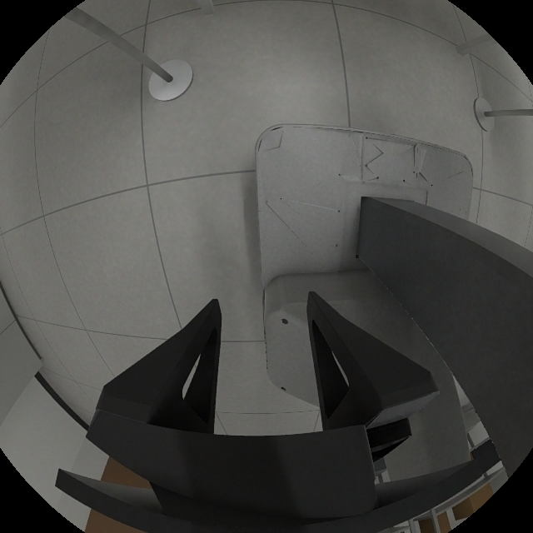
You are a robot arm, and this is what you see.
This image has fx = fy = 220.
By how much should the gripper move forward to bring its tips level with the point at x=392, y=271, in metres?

0.131 m

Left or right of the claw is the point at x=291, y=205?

Right

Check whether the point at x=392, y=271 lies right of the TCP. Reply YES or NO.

YES

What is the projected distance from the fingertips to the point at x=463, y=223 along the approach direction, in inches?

4.0 in

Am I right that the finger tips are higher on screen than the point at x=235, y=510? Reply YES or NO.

YES

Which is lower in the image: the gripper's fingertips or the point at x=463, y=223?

The gripper's fingertips

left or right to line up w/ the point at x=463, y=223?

Right

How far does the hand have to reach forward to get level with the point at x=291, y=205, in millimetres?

280 mm

